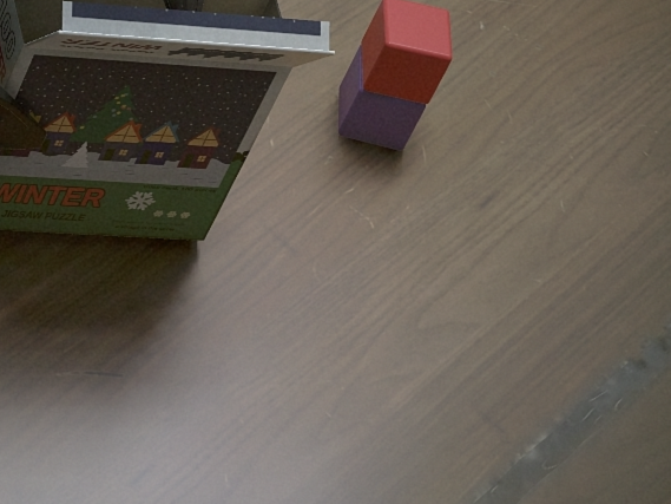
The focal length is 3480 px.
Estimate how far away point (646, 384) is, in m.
2.002
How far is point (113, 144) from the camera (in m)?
1.871
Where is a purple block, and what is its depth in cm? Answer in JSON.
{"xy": [359, 123], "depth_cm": 204.2}
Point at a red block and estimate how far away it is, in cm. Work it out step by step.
Pixel: (418, 56)
Endpoints: (396, 97), (417, 2)
Apparent size = sqrt((417 - 396)**2 + (97 - 2)**2) = 97 px
True size ~ 5.7 cm
Depth = focal length * true size / apparent size = 3480 * 5.7 / 97 = 204.5 cm
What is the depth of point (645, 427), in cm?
197.9
